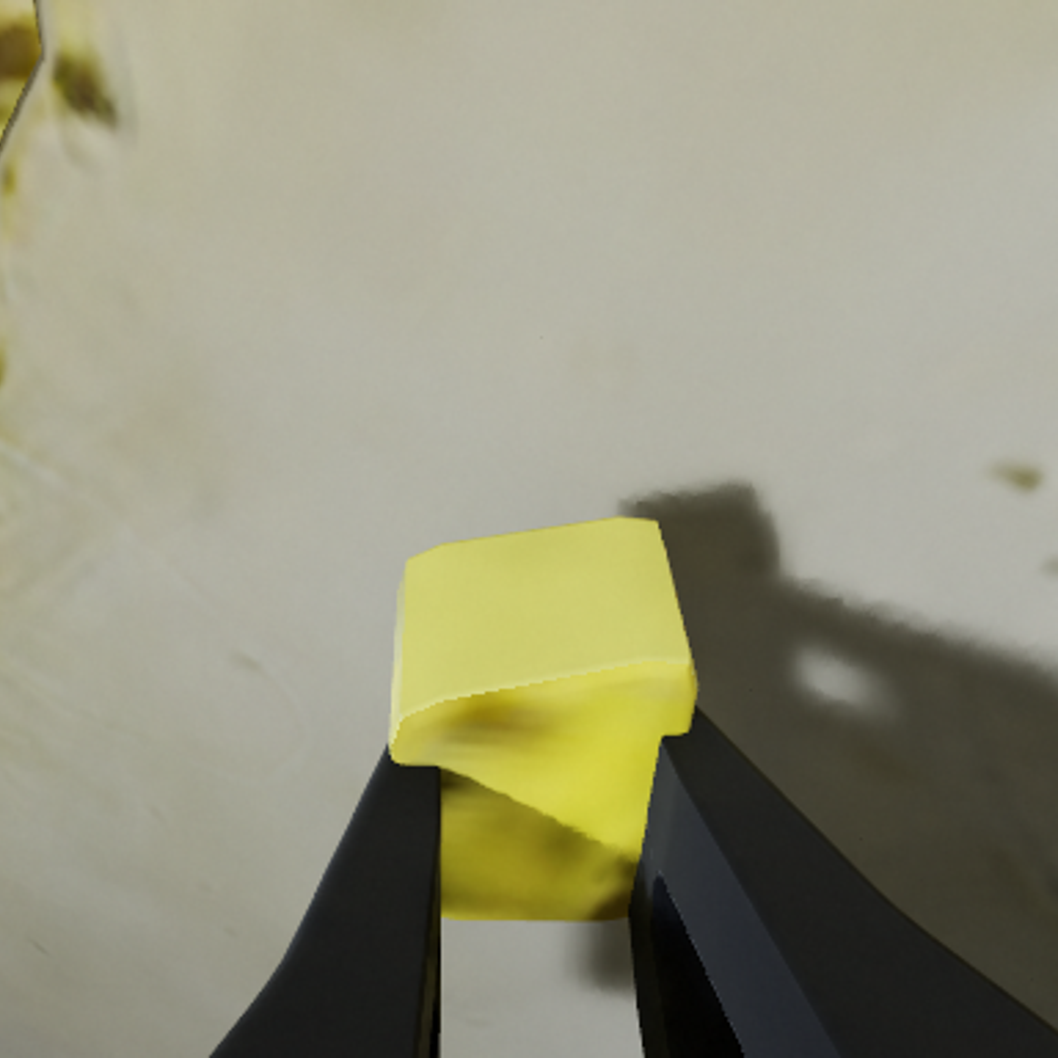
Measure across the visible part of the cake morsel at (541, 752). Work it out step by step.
Real size ≈ 3.2 cm
Opposite edges: (537, 919), (547, 526)
Size in the image = √((547 − 537)² + (919 − 526)²) = 393 px
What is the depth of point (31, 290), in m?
0.213
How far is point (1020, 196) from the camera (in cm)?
14.5
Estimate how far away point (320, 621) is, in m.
0.237
